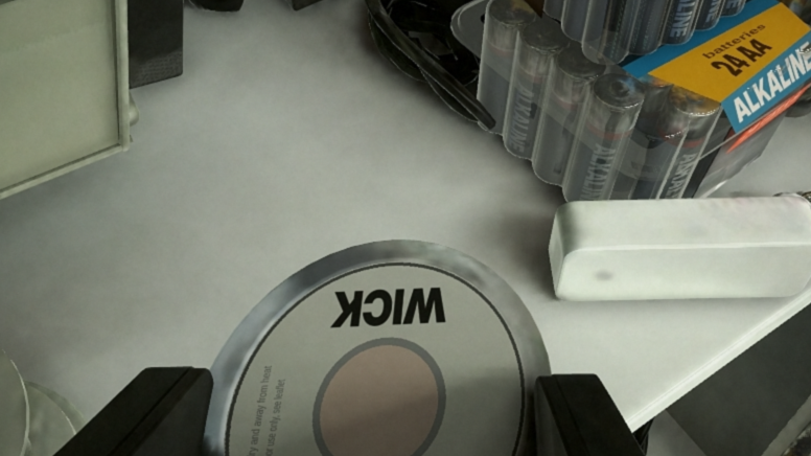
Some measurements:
Q: How should I move — left/right, up/down — so the gripper aims at the grey bin at (x=41, y=46)?
A: Left: 81 mm, up: 52 mm.
Q: So is the white rounded block at (x=666, y=260) left of the fingers, or right of them?
A: Right.
Q: how much further forward from the gripper tips to the grey bin at (x=41, y=46)
A: About 94 mm.
